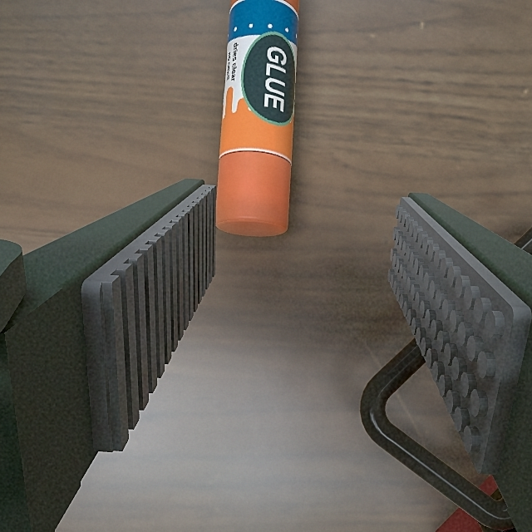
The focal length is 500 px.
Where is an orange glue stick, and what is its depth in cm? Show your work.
Position in the image: (251, 33)
Edge pixels: (225, 79), (294, 82)
Size in pixels = sqrt((294 - 225)^2 + (82 - 79)^2) = 69 px
Real size: about 2.6 cm
Depth = focal length * real size / size in pixels = 500 * 2.6 / 69 = 18.8 cm
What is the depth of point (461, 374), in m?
0.066
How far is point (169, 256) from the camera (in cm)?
7.7
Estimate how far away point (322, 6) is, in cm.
21.8
